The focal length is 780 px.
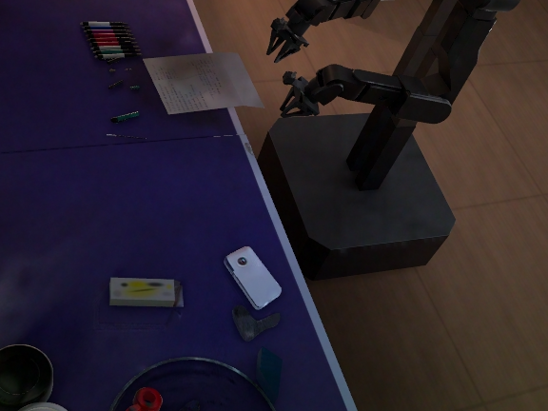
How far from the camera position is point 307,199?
2759 millimetres

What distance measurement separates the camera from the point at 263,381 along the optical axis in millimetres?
1690

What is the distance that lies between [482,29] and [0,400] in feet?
4.721

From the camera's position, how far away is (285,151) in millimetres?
2868

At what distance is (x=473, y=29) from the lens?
198.8cm

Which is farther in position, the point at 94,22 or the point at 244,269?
the point at 94,22

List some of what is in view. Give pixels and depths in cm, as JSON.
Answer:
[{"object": "short black cylinder", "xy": [25, 377], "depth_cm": 153.2}, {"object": "teal angular block", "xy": [266, 358], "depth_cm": 170.5}, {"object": "white rounded slab", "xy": [237, 261], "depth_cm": 186.6}, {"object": "dark grey v-shaped slab", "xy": [253, 329], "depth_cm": 177.6}]

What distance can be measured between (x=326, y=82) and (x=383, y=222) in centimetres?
89.5

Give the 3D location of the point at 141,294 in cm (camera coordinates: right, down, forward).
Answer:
(-29.7, 19.9, 172.9)

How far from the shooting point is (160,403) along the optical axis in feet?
5.186

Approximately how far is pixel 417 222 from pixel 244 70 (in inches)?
36.38

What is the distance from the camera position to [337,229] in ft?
8.898

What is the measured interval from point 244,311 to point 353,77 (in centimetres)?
68.5

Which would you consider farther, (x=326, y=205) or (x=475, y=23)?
(x=326, y=205)

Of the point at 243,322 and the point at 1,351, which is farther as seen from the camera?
the point at 243,322

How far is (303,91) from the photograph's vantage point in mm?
2051

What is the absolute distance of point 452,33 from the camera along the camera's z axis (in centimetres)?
203.3

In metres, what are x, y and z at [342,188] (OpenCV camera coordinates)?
(0.248, -0.061, 2.832)
